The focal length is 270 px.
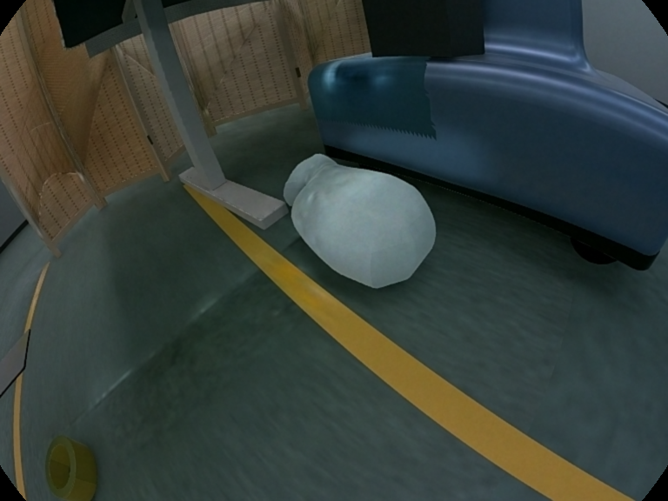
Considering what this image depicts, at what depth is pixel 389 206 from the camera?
1.091ft

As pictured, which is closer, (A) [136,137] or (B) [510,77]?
(B) [510,77]

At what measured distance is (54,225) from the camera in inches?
30.11

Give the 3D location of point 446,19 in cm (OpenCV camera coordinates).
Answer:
(14.3, -29.3, 23.9)

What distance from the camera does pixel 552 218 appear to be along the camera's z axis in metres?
0.300

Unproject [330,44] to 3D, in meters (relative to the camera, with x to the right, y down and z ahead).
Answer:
(-0.025, -1.307, 1.399)

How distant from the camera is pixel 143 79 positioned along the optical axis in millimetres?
779

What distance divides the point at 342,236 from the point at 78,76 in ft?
4.318

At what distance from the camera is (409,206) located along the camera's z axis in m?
0.334

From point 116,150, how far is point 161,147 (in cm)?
22.7

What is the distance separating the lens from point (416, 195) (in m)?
0.351

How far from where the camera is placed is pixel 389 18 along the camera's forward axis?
291 mm

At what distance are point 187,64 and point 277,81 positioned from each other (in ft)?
1.752

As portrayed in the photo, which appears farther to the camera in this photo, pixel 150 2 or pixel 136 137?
pixel 136 137

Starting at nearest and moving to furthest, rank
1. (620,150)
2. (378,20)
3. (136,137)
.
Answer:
1. (620,150)
2. (378,20)
3. (136,137)

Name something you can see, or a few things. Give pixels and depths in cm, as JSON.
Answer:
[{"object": "white bag", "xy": [364, 234], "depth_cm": 32.8}]

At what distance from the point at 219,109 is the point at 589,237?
163.3 centimetres

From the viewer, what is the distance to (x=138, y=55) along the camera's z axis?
28.49 inches
